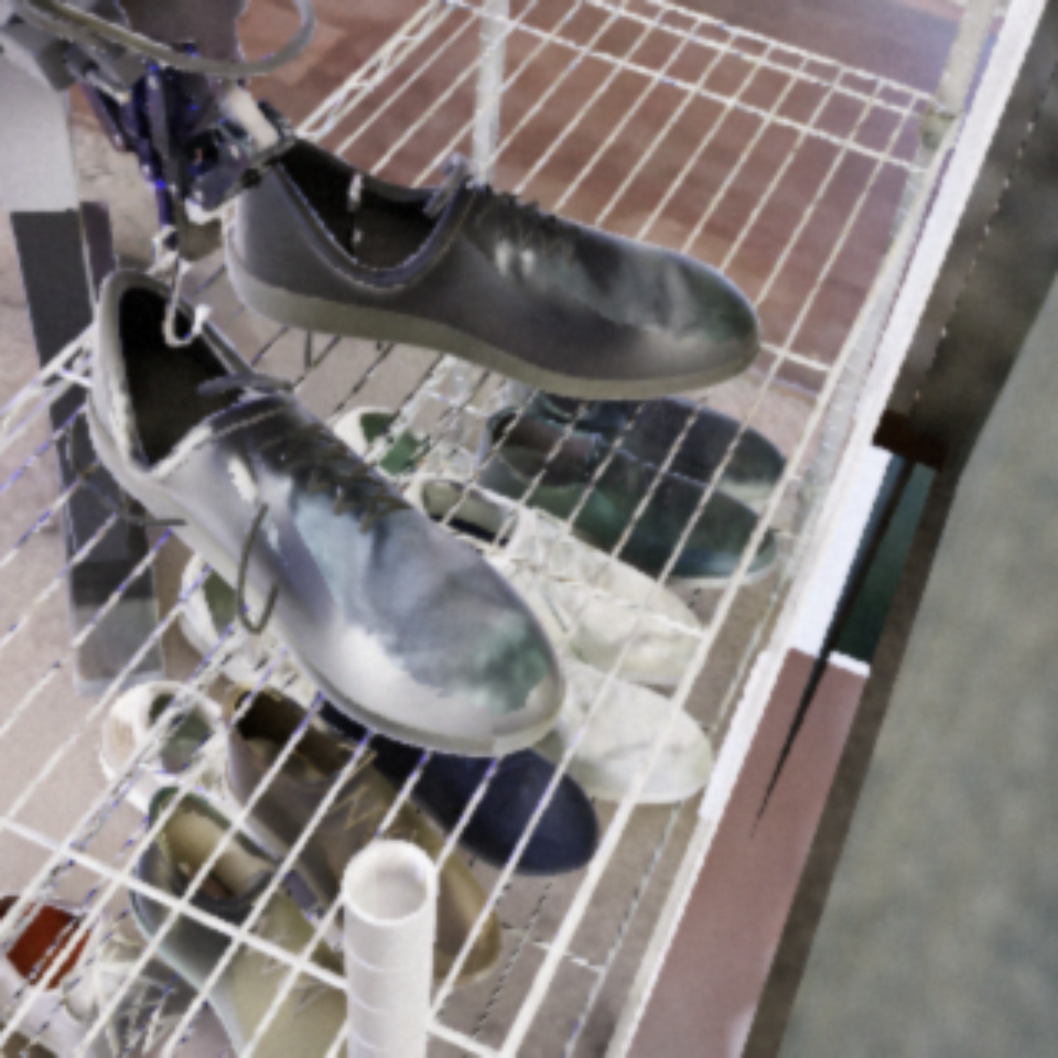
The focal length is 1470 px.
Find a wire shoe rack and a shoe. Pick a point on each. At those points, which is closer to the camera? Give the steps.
Wire shoe rack: pixel (371, 891), depth ≈ 35.8 cm
Shoe: pixel (236, 457), depth ≈ 68.4 cm
Comparison: 35.8 < 68.4
Answer: wire shoe rack
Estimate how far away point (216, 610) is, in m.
1.40
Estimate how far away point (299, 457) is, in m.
0.69
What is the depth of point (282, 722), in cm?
113.0
